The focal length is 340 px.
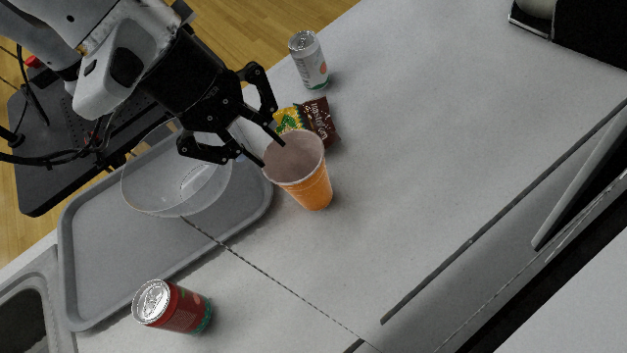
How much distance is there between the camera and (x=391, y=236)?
0.48 metres

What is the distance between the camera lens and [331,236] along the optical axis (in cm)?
51.2

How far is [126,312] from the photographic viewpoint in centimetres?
54.8

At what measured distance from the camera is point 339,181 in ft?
1.83

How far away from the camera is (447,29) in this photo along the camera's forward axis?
0.67m

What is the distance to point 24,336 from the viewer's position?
0.70 metres

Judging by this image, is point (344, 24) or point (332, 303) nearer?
point (332, 303)

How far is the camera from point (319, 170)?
1.482 feet

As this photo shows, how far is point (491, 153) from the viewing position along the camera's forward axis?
507 millimetres

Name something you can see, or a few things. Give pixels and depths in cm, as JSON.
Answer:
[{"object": "orange plastic cup", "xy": [303, 184], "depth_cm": 44.9}, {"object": "silver soda can", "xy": [301, 42], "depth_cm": 61.3}, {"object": "red soda can", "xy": [153, 307], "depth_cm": 42.1}]

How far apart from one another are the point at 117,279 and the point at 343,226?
15.90 inches

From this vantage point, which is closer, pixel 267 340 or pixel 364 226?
pixel 267 340

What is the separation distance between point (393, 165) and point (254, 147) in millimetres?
270

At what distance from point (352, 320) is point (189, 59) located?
1.199 feet

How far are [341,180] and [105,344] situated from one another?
45.3 centimetres

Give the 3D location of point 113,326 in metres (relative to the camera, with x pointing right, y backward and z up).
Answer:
(-0.322, -0.542, -0.240)

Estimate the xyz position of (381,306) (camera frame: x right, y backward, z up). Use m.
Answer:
(0.089, -0.442, -0.170)

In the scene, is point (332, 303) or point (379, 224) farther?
point (379, 224)
